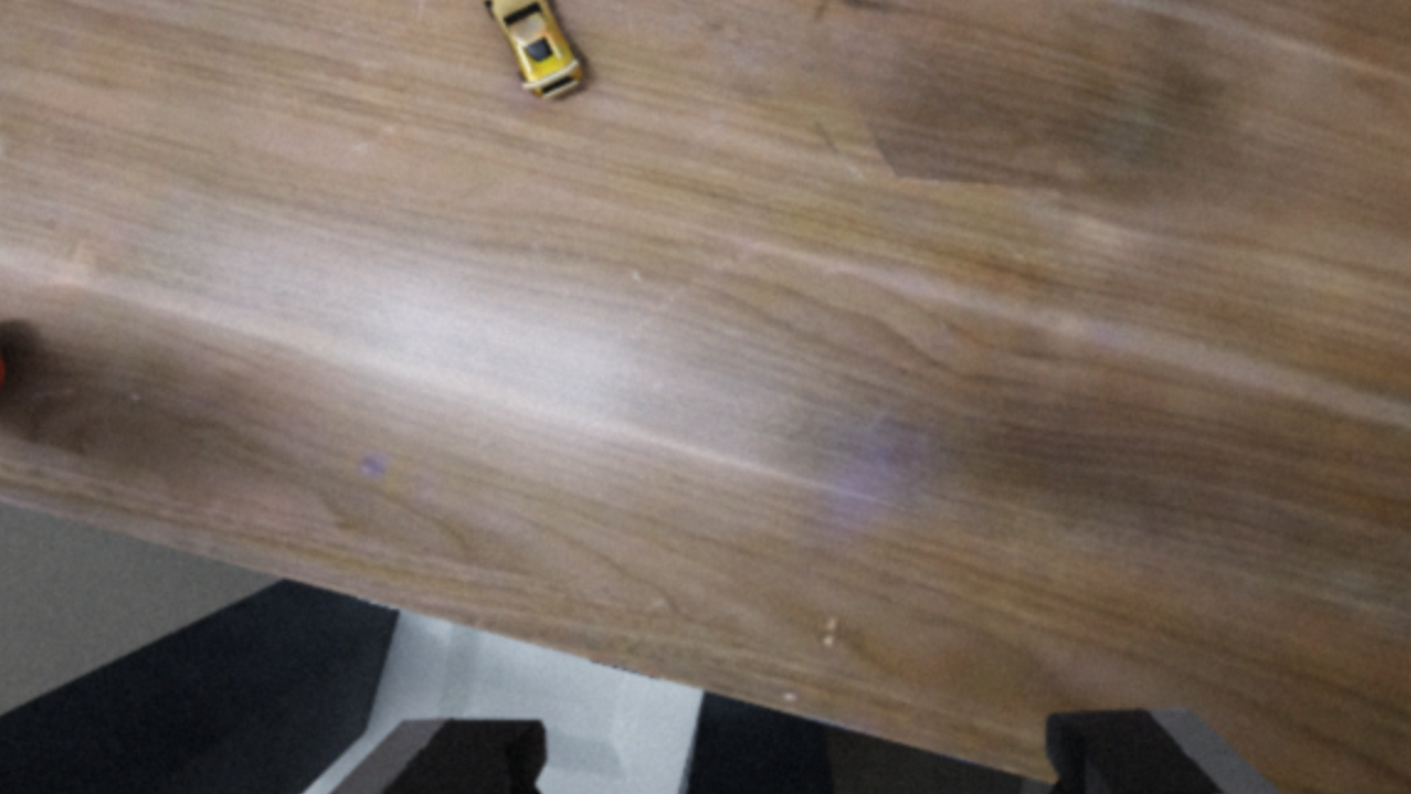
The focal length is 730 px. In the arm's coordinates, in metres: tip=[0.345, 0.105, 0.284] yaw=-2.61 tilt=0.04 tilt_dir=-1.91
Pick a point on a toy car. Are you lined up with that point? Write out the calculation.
Toy car: pixel (536, 43)
Where the gripper would land: (770, 444)
Offset right in the picture ≈ -0.109 m
Offset up in the picture ≈ 0.199 m
Picture right, in the arm's axes = (cos(yaw), sin(yaw)) = (cos(-2.61), sin(-2.61)) = (-0.862, -0.507)
Picture up, in the arm's axes = (-sin(yaw), cos(yaw)) = (0.507, -0.862)
Move = offset right × picture right + offset up × picture up = -0.109 × (-0.862, -0.507) + 0.199 × (0.507, -0.862) = (0.195, -0.116) m
New position = tip + move = (0.345, 0.105) + (0.195, -0.116) = (0.540, -0.011) m
Length of the move = √(0.195² + (-0.116)²) = 0.227 m
Lined up (within 0.02 m)? 0.227 ≥ 0.02, so no
